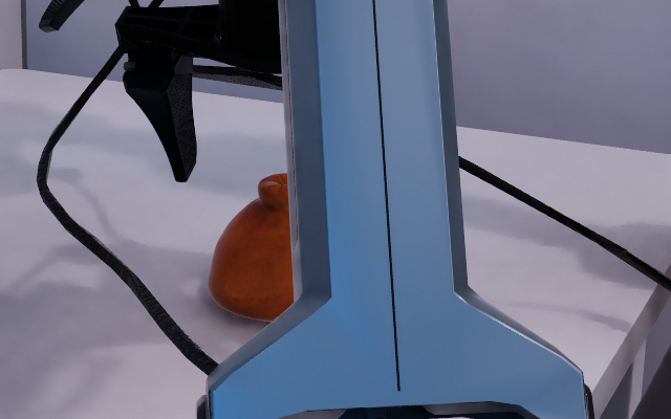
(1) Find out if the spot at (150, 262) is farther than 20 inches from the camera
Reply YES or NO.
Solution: YES
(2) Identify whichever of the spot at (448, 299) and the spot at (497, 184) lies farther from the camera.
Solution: the spot at (497, 184)
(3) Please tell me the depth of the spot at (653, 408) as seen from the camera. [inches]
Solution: 32.2 inches
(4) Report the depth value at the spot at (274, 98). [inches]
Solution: 55.0 inches
